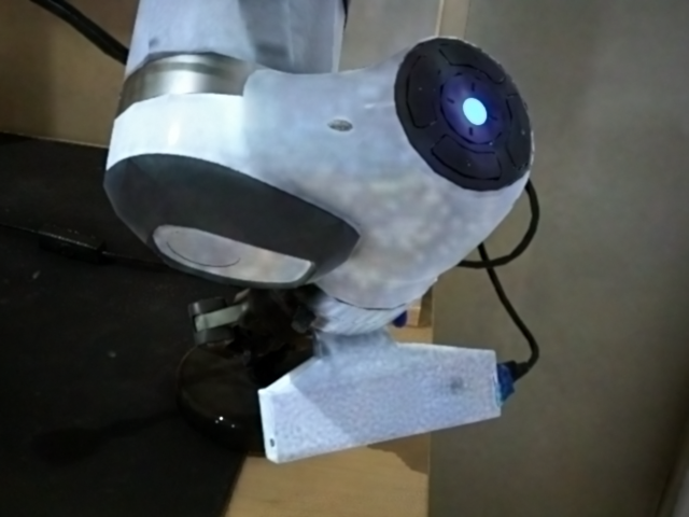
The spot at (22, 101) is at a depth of 1.09 meters.
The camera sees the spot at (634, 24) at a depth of 1.04 meters.
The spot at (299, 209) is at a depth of 0.44 meters.
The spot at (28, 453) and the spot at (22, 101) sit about 0.51 meters from each other.
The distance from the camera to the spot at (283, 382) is 0.56 meters.
